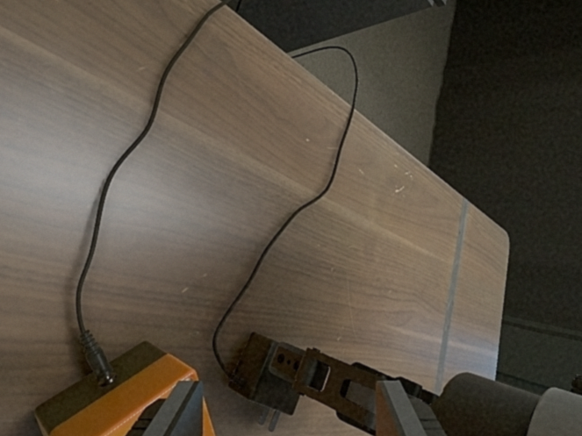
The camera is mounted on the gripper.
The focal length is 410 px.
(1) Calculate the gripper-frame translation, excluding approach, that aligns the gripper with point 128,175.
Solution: left by 11 centimeters / up by 8 centimeters
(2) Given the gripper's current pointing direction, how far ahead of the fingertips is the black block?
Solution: 19 centimeters
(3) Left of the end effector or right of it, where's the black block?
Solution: left
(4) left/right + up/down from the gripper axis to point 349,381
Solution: right by 3 centimeters / down by 4 centimeters
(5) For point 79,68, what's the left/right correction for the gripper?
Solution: left by 14 centimeters
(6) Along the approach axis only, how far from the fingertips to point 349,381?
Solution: 11 centimeters
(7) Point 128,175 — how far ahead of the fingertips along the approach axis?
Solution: 15 centimeters
